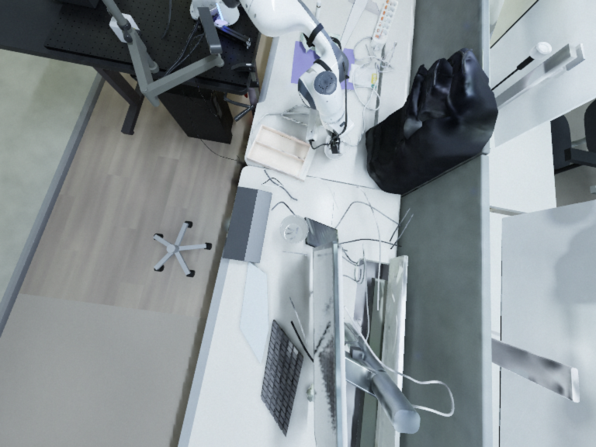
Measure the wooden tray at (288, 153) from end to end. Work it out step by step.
Actual size ≈ 27.9 cm
Opposite edges: (253, 141), (310, 164)
Size in the image = √((310 − 253)² + (164 − 141)²) = 61 px
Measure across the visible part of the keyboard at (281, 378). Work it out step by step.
Actual size ≈ 13.4 cm
Opposite edges: (263, 375), (298, 381)
Size in the image = √((298 − 263)² + (381 − 375)²) = 36 px
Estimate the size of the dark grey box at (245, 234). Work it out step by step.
Actual size ≈ 30.3 cm
Opposite edges: (241, 260), (254, 188)
Size in the image = √((254 − 241)² + (260 − 188)²) = 73 px
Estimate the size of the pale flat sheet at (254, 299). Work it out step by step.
Actual size ≈ 33.8 cm
Opposite edges: (254, 264), (254, 353)
Size in the image = 353 − 264 = 89 px
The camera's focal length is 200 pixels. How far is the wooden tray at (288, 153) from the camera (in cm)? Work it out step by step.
Distance from the camera = focal length × actual size / size in the image = 200 × 27.9 / 61 = 91.5 cm
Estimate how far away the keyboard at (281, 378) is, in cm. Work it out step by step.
Distance from the camera = focal length × actual size / size in the image = 200 × 13.4 / 36 = 74.4 cm
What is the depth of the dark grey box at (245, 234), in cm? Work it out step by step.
Distance from the camera = focal length × actual size / size in the image = 200 × 30.3 / 73 = 83.0 cm
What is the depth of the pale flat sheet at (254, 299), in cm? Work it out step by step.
Distance from the camera = focal length × actual size / size in the image = 200 × 33.8 / 89 = 76.0 cm
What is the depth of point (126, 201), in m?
1.559
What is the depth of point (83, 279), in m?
1.443
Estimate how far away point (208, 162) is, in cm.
166.3
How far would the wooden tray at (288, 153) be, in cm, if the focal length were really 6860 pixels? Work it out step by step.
Distance from the camera = focal length × actual size / size in the image = 6860 × 27.9 / 61 = 3137.6 cm
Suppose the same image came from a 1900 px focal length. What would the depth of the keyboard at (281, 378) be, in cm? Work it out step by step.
Distance from the camera = focal length × actual size / size in the image = 1900 × 13.4 / 36 = 707.2 cm
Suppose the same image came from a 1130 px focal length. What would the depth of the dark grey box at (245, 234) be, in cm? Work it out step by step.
Distance from the camera = focal length × actual size / size in the image = 1130 × 30.3 / 73 = 469.0 cm
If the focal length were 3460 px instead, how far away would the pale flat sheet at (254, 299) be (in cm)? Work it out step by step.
Distance from the camera = focal length × actual size / size in the image = 3460 × 33.8 / 89 = 1314.0 cm
